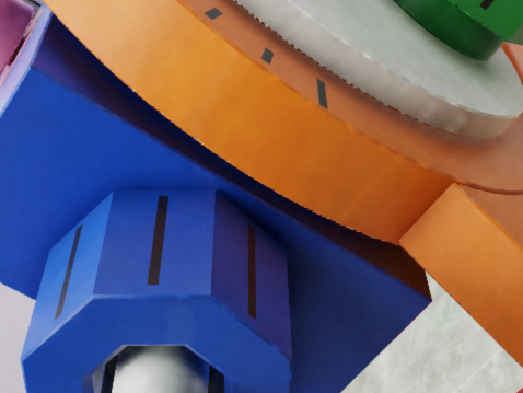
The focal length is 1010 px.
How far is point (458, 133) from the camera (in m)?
0.133
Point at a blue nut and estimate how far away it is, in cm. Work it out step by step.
Location: (231, 288)
Opposite edges: (25, 339), (290, 339)
Size in the image = 290 - 25 = 265 px
Physical size ≈ 2.9 cm
Depth = focal length × physical size / size in the image = 1010 × 2.9 / 265 = 11.1 cm
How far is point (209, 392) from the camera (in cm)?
12.3
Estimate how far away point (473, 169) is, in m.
0.130
